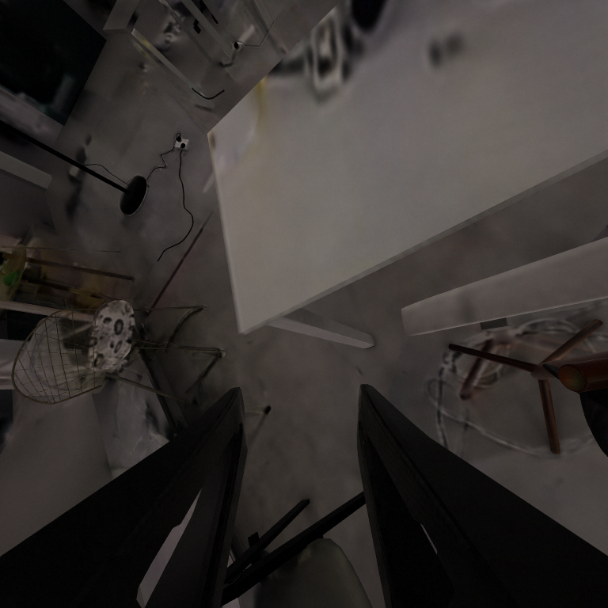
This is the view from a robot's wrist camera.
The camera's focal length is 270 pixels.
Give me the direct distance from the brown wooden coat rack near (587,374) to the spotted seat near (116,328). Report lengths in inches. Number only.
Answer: 63.5
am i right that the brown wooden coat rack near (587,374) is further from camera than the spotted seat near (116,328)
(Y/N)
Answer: N
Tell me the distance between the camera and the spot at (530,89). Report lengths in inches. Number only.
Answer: 13.3
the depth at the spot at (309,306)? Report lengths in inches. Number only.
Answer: 52.3
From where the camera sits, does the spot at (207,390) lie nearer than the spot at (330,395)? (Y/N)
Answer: N
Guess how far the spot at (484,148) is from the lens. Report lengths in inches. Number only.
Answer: 13.8
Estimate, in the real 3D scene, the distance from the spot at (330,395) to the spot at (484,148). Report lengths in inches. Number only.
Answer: 40.3
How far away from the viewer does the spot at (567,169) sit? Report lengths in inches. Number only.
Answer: 11.8
